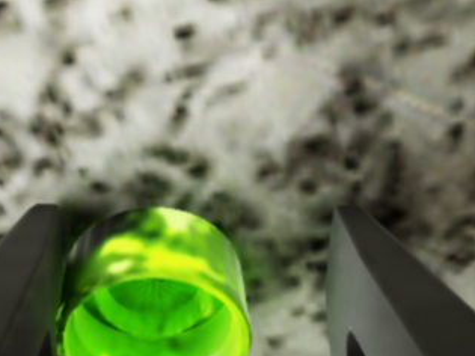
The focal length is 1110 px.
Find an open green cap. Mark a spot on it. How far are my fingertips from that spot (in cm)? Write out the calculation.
Where the fingertips would meet: at (195, 248), depth ≈ 13.1 cm
Open green cap: at (137, 343), depth ≈ 13.8 cm
Forward = object depth - fingertip depth = 13.8 - 13.1 = 0.7 cm
Right of the fingertips ≈ -0.7 cm
Down from the fingertips ≈ 1.3 cm
Distance = √(forward² + right² + down²) = √(0.7² + (-0.7)² + 1.3²) = 1.6 cm
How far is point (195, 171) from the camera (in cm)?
12.7
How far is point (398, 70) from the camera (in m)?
0.119
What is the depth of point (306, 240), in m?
0.132
